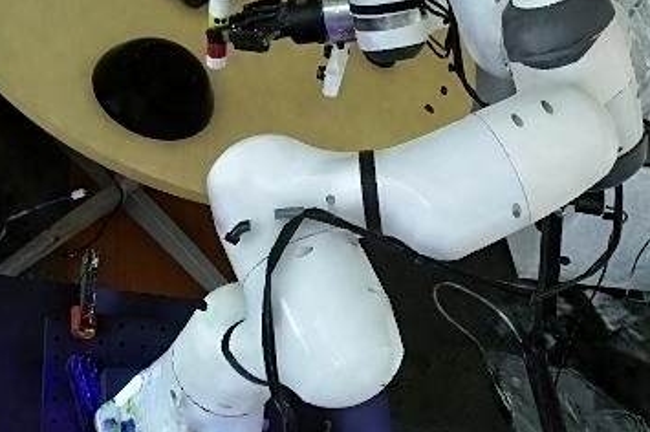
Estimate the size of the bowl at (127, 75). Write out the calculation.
Physical size ≈ 19.4 cm
Edge pixels: (98, 59), (212, 116)
Size in pixels = sqrt((212 - 98)^2 + (116 - 59)^2) = 127 px
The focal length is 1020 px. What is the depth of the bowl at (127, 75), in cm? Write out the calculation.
Distance from the camera = focal length * physical size / size in pixels = 1020 * 19.4 / 127 = 155.8 cm
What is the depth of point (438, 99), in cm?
187.8
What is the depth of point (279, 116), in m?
1.682
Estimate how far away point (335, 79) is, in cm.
143.9
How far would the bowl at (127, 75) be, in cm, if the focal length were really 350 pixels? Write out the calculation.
Distance from the camera = focal length * physical size / size in pixels = 350 * 19.4 / 127 = 53.5 cm
